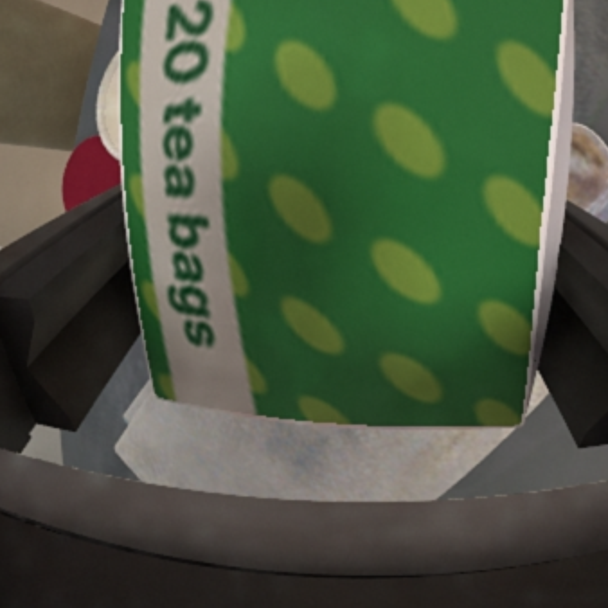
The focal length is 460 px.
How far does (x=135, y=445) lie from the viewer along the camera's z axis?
27.0cm

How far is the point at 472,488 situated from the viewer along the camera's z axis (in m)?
0.275

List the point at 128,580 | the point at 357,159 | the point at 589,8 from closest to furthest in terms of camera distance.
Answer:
1. the point at 128,580
2. the point at 357,159
3. the point at 589,8

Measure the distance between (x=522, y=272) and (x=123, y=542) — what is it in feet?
0.199

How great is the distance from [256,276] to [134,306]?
2.7 centimetres

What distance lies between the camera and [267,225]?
0.216 ft

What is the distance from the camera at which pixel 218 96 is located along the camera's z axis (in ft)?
0.198

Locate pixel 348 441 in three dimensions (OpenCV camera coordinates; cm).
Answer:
(2.1, 6.7, 21.3)

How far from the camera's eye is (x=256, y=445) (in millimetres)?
233

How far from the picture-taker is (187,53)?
0.059 meters

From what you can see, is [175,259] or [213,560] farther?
[175,259]

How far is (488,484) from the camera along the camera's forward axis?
27.1 cm

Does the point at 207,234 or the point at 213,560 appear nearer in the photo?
the point at 213,560

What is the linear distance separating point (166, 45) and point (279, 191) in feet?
0.095

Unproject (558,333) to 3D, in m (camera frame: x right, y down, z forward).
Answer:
(0.041, 0.006, 0.066)

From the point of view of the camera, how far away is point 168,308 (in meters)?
0.076

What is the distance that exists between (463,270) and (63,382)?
60mm

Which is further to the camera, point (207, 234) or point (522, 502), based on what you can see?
point (207, 234)

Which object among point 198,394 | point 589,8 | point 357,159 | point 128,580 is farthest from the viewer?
point 589,8

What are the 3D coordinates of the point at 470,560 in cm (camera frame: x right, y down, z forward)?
(0.9, 1.5, 2.2)

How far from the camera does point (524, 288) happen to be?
0.207 ft
